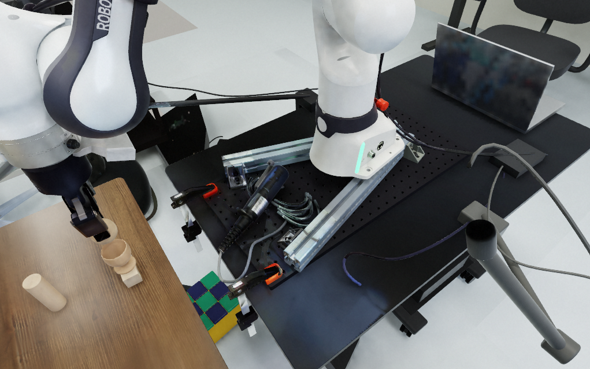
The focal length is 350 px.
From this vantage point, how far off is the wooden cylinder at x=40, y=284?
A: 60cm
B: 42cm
A

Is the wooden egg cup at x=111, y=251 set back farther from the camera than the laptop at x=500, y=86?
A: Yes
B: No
B

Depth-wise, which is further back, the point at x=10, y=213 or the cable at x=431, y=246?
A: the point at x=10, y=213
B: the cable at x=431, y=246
A

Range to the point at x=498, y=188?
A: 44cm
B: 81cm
B

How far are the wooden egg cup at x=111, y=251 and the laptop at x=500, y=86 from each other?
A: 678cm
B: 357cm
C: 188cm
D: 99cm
D

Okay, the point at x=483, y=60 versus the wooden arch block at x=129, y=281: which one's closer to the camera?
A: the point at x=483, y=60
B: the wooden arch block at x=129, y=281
B

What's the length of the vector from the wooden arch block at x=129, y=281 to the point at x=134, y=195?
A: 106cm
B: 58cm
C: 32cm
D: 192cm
A

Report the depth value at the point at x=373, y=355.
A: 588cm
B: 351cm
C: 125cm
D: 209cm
C

